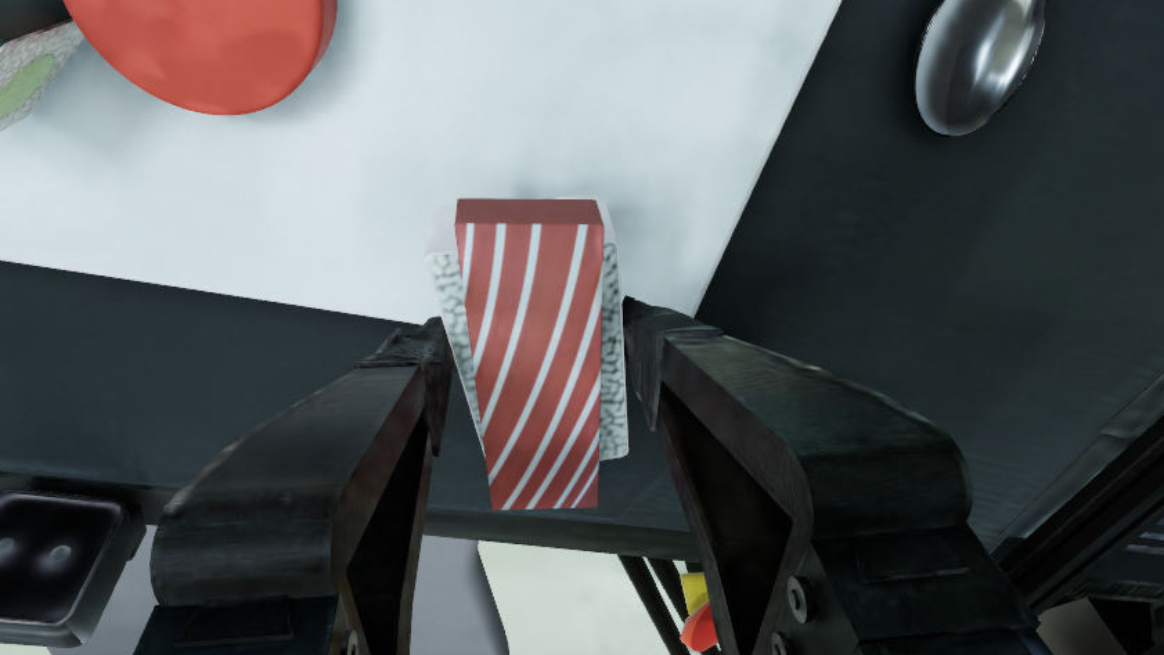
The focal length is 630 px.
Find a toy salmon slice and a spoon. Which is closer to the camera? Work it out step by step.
Toy salmon slice: at (557, 330), depth ~ 12.0 cm
Spoon: at (969, 36), depth ~ 16.2 cm
Comparison: 12.0 < 16.2
Answer: toy salmon slice
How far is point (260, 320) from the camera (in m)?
0.200
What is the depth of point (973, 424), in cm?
25.6
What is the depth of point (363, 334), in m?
0.207
